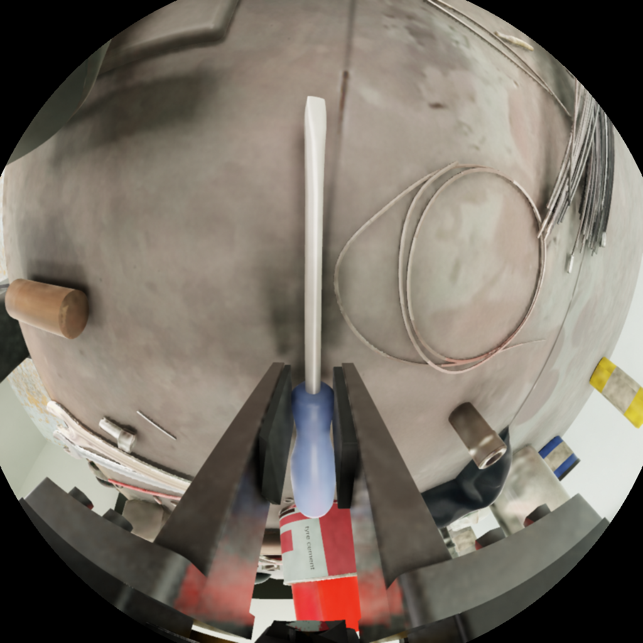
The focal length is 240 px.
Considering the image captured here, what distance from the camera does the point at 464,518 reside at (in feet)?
1.033

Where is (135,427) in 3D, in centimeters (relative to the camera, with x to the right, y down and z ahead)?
(-11.9, 6.8, 11.3)

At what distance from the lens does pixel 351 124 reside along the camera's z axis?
0.219 ft

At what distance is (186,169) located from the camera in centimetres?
6.6

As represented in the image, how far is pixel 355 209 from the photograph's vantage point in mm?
81

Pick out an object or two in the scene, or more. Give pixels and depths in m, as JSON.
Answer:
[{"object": "short brown cylinder", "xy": [70, 312], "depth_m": 0.063}, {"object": "flat wrench", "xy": [74, 436], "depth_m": 0.107}, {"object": "metal socket", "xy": [482, 454], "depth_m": 0.104}, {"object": "coiled cable", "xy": [480, 168], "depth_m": 0.074}]

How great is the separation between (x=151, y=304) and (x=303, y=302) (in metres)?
0.065

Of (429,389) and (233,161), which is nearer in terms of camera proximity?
(233,161)

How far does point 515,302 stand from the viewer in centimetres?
11.0

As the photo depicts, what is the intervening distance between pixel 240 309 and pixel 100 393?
114 millimetres

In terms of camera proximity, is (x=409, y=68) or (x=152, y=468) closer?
(x=409, y=68)

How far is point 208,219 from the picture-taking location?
75 millimetres

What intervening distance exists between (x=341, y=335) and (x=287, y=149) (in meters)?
0.076

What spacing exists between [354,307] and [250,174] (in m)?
0.065

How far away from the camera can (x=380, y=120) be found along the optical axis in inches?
2.62

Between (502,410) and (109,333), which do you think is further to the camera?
(502,410)

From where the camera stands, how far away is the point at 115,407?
4.12 inches

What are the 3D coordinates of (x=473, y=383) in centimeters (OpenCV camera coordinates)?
(9.8, 4.0, 13.3)
